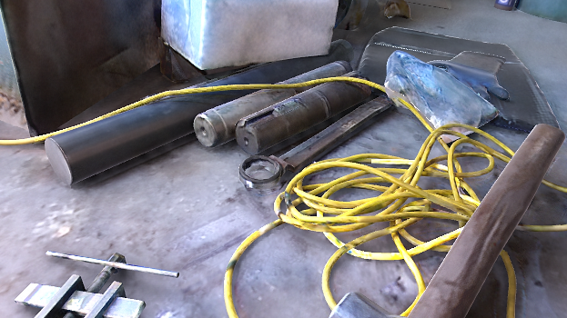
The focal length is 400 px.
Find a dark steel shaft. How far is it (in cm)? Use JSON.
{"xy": [288, 111], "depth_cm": 49.8}
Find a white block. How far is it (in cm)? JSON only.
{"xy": [207, 34], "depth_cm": 53.0}
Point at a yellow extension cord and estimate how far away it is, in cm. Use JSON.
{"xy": [466, 207], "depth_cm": 40.0}
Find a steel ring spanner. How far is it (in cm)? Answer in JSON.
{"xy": [354, 119], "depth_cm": 56.6}
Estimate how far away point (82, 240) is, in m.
0.348
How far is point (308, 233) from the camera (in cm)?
38.5
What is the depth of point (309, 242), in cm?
37.5
